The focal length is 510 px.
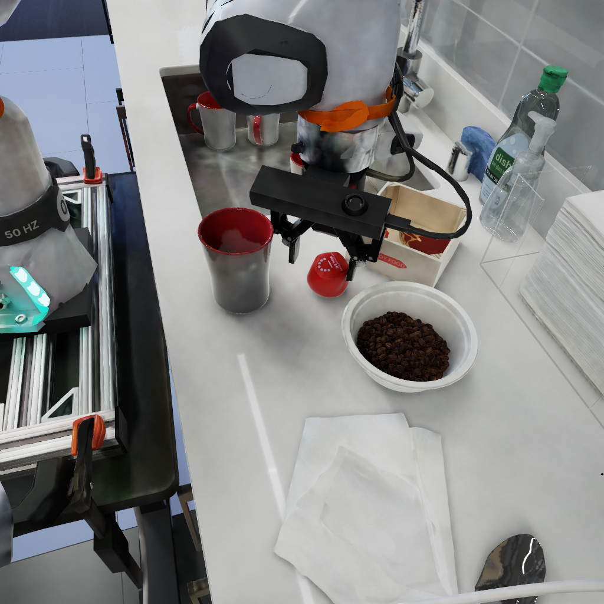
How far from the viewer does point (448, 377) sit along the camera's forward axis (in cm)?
53.6

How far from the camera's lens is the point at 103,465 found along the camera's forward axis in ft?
1.814

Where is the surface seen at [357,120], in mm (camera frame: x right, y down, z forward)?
(51, -168, 467)

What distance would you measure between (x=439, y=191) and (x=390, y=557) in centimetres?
59.7

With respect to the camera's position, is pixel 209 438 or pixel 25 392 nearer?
pixel 209 438

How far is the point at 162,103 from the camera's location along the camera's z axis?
1.016 m

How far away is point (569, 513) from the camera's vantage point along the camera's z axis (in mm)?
504

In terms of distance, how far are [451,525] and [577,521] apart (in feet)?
0.418

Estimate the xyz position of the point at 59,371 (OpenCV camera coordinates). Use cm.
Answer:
(-30.0, 8.7, 62.8)

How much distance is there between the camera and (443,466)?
525 millimetres

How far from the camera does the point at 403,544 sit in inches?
18.58

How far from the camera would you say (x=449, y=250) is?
68.7 cm

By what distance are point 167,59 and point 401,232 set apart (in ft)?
2.465

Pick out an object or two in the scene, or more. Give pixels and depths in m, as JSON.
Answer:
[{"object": "red ball", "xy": [332, 265], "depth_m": 0.658}, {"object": "white napkins", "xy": [355, 527], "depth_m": 0.480}, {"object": "coffee beans", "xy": [399, 333], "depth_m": 0.608}, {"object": "white bowl", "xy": [426, 301], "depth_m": 0.627}]

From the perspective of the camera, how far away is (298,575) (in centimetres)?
45.4

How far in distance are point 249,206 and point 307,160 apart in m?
0.586

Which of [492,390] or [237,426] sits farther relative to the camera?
[492,390]

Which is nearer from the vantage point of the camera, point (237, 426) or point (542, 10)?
point (237, 426)
